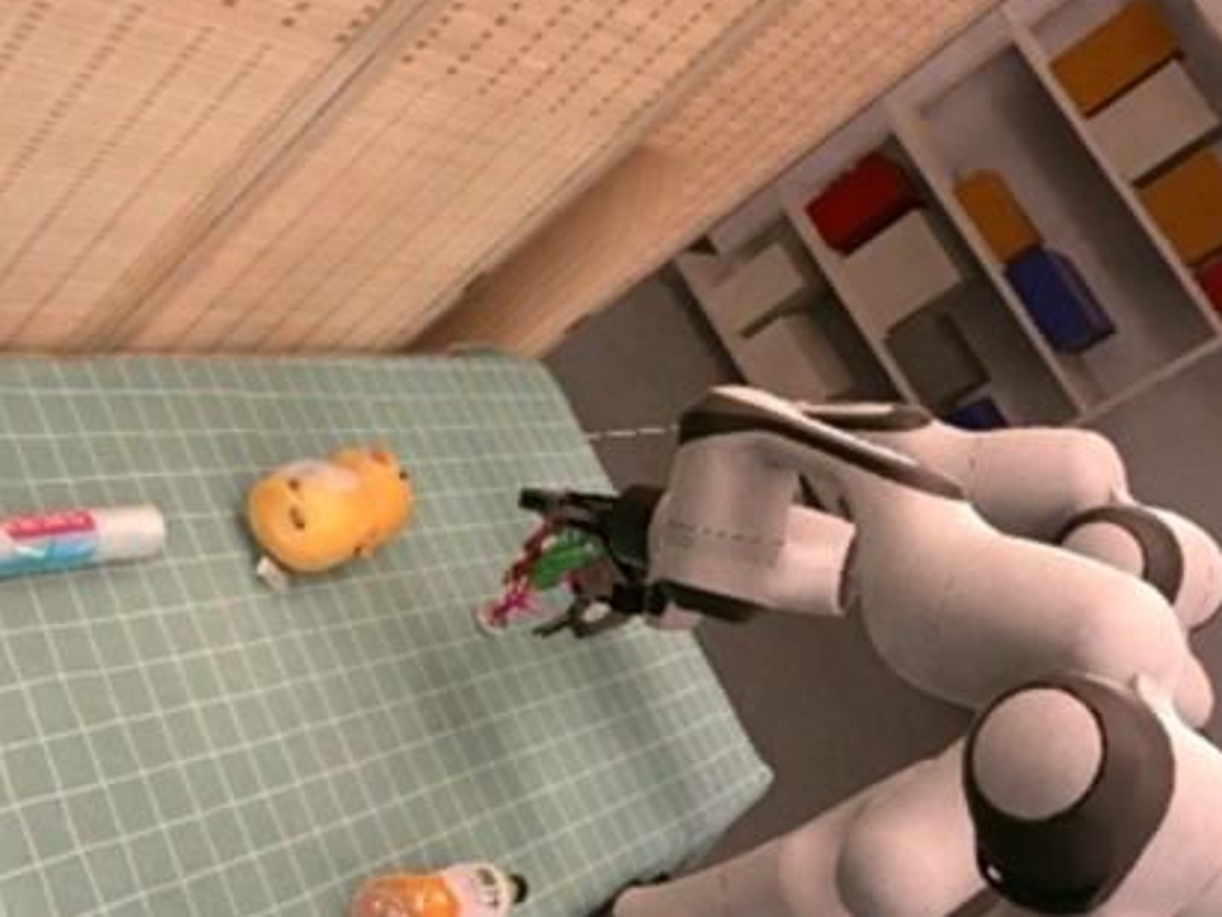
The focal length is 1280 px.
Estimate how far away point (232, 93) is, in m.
1.02
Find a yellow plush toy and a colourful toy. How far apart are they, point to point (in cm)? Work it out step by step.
Yellow plush toy: at (306, 519), depth ≈ 125.2 cm
Colourful toy: at (486, 616), depth ≈ 126.7 cm
Offset across the image ≈ 20.1 cm
Depth offset = 126.7 − 125.2 = 1.5 cm
Distance = √(offset across the image² + depth offset²) = √(20.1² + 1.5²) = 20.2 cm
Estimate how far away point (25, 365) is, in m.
1.20
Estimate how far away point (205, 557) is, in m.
1.24
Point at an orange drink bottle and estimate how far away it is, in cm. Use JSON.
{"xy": [471, 888], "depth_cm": 117.3}
